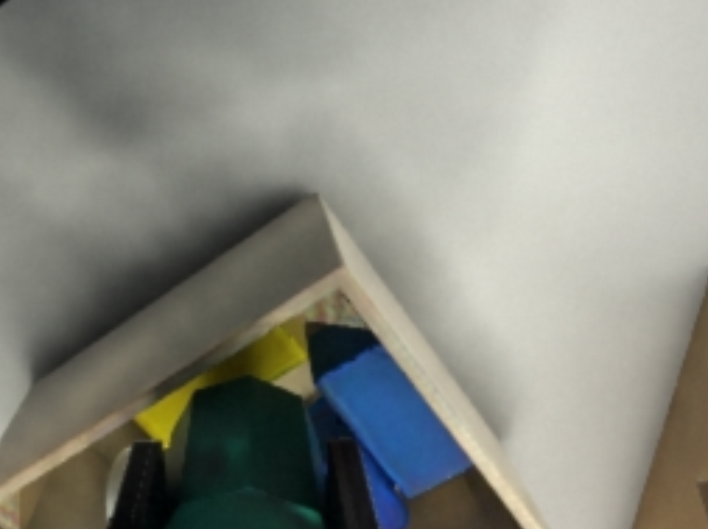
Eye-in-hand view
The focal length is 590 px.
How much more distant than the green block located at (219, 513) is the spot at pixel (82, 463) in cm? 8.7
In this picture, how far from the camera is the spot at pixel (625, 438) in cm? 25.8
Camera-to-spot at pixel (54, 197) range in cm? 18.1
